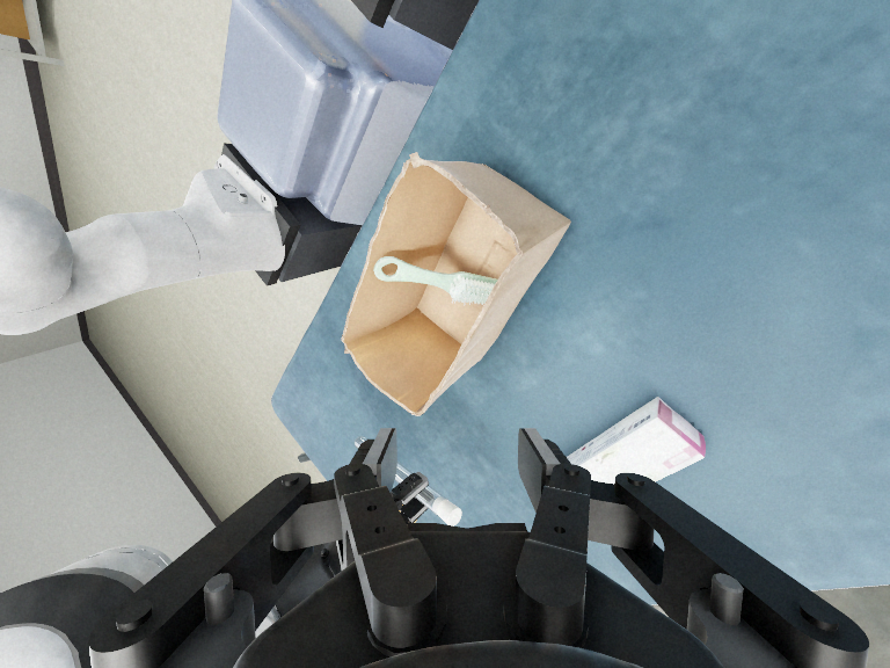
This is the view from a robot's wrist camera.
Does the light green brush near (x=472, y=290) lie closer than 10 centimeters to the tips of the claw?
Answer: no
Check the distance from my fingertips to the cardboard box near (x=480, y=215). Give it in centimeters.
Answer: I'd put it at 34.4 centimeters.
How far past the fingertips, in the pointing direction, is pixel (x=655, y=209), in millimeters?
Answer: Still 204 millimeters.
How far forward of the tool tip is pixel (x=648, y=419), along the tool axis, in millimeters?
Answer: 219 millimeters along the approach axis.
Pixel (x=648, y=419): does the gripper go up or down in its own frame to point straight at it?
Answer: Go down.
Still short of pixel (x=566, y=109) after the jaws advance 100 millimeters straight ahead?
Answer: yes
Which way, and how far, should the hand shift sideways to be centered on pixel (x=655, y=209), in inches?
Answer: Best guess: 7.9 inches right.
